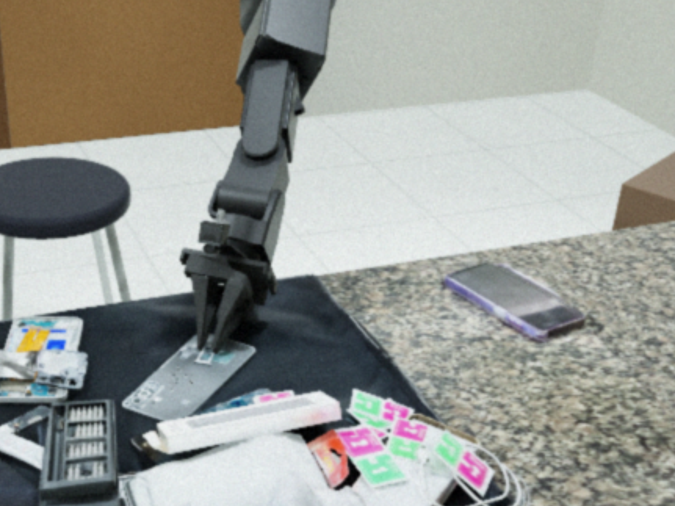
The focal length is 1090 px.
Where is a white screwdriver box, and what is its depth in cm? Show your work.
Pixel: (185, 428)
Edge pixels: (148, 441), (339, 403)
Span in pixels = sqrt((339 - 148)^2 + (441 - 403)^2) = 195 px
True span ≈ 18.1 cm
Depth = focal length * true span / span in pixels = 1090 * 18.1 / 195 = 101.2 cm
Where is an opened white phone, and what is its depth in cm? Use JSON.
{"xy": [61, 334], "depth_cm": 122.0}
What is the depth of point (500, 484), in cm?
104.0
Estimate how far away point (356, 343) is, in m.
1.222
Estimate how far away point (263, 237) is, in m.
1.198
